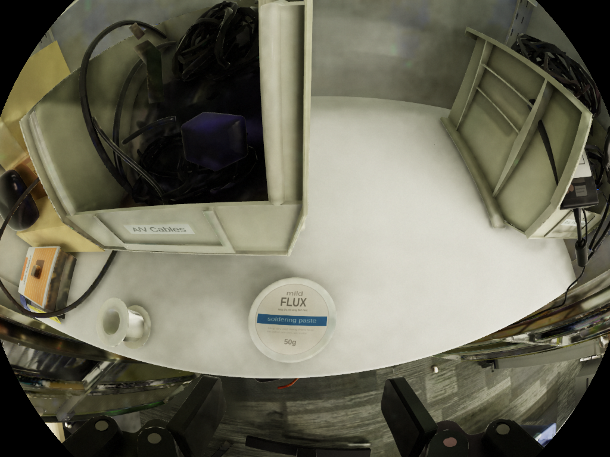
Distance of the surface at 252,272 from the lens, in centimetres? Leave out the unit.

18.3

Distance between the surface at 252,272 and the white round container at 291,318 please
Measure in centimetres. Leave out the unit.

6.3

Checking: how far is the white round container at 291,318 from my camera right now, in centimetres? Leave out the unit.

13.6

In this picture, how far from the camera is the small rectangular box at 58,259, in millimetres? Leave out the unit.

149

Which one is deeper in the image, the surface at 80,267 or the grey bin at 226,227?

surface at 80,267

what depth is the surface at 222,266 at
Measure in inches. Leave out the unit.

7.3

